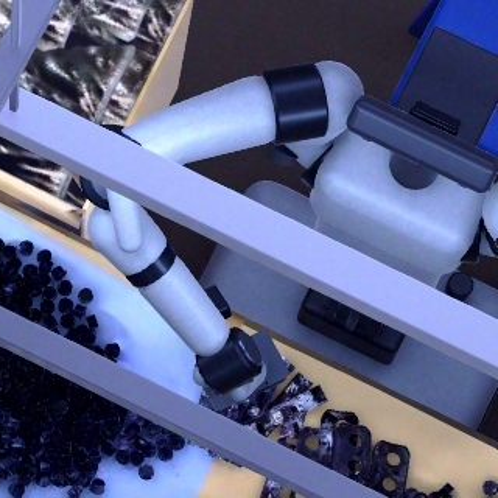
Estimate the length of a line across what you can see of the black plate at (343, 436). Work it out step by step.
Physical size ≈ 5.1 cm
Edges: (333, 453), (370, 455)
Apparent size = √((370 − 333)² + (455 − 453)²) = 37 px
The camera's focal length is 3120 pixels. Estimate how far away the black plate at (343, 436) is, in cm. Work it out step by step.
Distance from the camera = focal length × physical size ÷ apparent size = 3120 × 5.1 ÷ 37 = 430.1 cm
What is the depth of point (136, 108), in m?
4.168
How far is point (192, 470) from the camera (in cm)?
408.7
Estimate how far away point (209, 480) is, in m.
4.085
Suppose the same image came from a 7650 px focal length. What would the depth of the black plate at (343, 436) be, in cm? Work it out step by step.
Distance from the camera = focal length × physical size ÷ apparent size = 7650 × 5.1 ÷ 37 = 1054.5 cm
